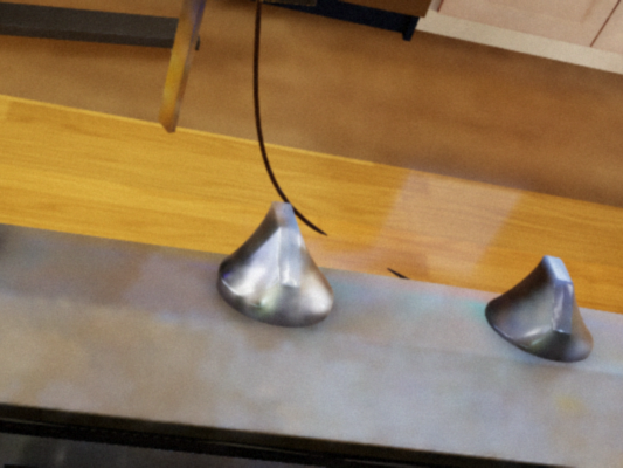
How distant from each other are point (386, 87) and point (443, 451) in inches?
66.97

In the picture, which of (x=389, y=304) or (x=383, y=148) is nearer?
(x=389, y=304)

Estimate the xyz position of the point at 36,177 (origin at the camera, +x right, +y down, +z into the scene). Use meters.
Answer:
(-0.525, -0.108, 1.470)

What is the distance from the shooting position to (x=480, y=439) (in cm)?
27.5

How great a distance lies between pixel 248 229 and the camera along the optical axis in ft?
4.967

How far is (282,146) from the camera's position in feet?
5.524

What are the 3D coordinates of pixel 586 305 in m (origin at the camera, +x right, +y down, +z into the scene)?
(0.572, 0.150, 1.604)

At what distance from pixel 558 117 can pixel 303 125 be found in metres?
0.709

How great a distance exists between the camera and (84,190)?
1478 millimetres

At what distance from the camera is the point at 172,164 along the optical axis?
1.574m

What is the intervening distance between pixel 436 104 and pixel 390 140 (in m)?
0.207

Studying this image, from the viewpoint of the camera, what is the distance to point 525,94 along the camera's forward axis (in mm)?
2029

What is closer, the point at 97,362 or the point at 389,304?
the point at 97,362

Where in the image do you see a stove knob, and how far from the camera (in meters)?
(296,291), 0.292 meters

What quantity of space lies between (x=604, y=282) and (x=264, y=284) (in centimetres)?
151.5

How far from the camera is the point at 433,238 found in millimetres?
1620

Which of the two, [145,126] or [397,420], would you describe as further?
[145,126]

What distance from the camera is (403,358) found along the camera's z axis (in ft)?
0.974
